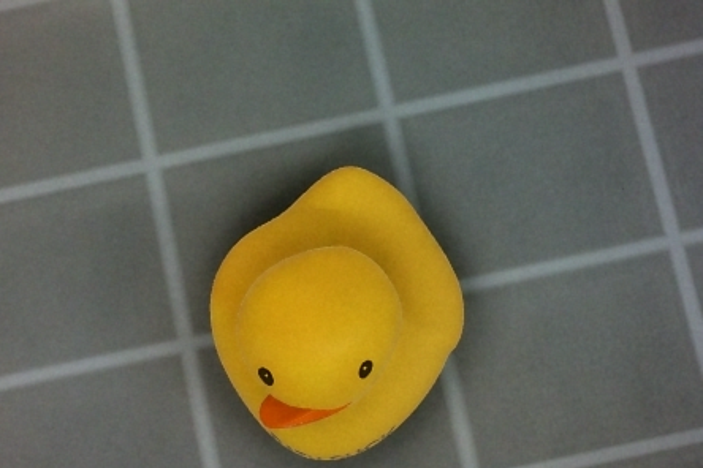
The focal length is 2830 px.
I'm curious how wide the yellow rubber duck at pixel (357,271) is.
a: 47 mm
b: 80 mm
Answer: a
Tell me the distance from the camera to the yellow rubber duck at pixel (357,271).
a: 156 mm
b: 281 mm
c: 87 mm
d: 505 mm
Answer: d
